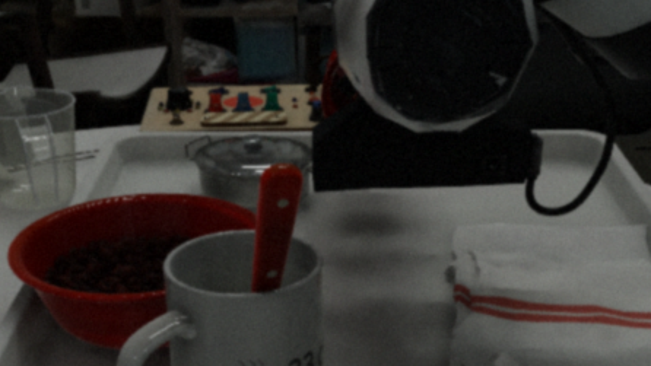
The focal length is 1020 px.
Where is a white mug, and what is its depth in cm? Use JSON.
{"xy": [215, 336], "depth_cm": 49.4}
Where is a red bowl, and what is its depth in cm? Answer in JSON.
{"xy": [207, 215], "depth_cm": 70.2}
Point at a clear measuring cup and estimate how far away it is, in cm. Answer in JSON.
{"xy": [32, 156], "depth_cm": 78.9}
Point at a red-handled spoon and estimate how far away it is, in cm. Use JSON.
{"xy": [288, 190], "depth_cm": 42.9}
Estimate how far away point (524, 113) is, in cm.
208.6
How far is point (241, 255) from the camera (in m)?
0.56
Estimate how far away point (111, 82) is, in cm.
246.3
